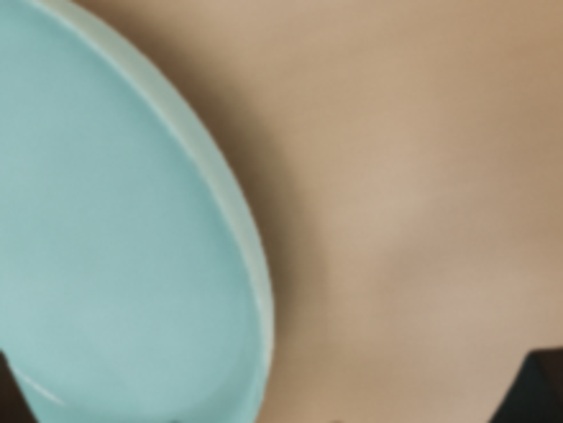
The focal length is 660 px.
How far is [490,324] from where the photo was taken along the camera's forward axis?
0.526 feet

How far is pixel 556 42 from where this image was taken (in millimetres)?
121

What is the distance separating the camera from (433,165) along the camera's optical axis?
145 millimetres

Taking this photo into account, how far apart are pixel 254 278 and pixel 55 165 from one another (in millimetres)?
74

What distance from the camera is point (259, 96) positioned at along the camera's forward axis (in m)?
0.153

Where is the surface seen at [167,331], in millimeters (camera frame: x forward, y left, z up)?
(202, 35, -38)

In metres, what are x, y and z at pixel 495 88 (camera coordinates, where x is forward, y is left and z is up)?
(0.131, -0.045, 0.025)

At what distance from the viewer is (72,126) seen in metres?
0.176

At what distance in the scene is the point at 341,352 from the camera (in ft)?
0.601

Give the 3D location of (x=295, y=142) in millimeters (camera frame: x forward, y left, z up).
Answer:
(156, -3, 16)

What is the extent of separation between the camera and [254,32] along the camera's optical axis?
0.145m

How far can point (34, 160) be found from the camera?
18.8 centimetres

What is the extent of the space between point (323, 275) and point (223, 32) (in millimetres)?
67

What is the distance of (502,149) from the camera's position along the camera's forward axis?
5.40 inches

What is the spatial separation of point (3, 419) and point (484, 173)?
0.381ft
